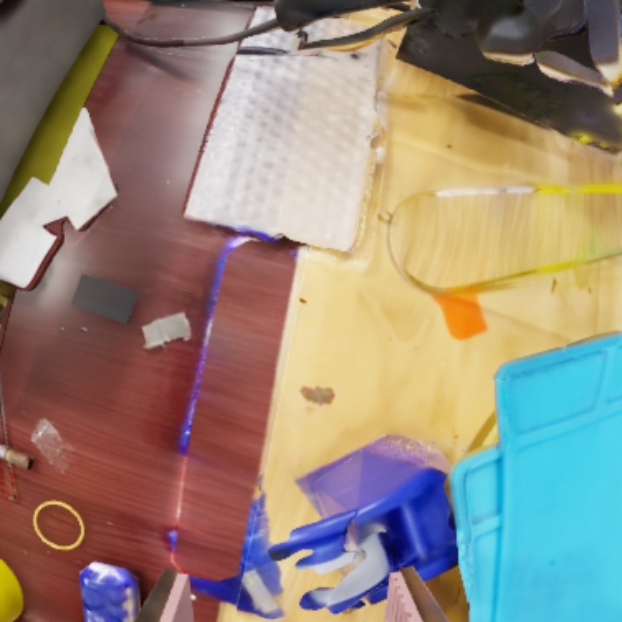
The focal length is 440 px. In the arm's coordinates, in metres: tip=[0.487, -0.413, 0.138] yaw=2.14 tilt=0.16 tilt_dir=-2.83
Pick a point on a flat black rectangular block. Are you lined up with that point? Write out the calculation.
Flat black rectangular block: at (98, 298)
Going straight down, the gripper lands at: (275, 486)
Error right in the picture ≈ -0.107 m
Error up in the picture ≈ 0.106 m
Picture right, in the arm's axes = (cos(yaw), sin(yaw)) = (cos(2.14), sin(2.14)) = (-0.539, 0.842)
Picture up, in the arm's axes = (-sin(yaw), cos(yaw)) = (-0.842, -0.539)
Move = error right × picture right + error up × picture up = -0.107 × (-0.539, 0.842) + 0.106 × (-0.842, -0.539) = (-0.032, -0.147) m
Target = tip + move = (0.487, -0.413) + (-0.032, -0.147) = (0.455, -0.560) m
Length of the move = √((-0.032)² + (-0.147)²) = 0.150 m
Lined up (within 0.02 m)? 0.150 ≥ 0.02, so no
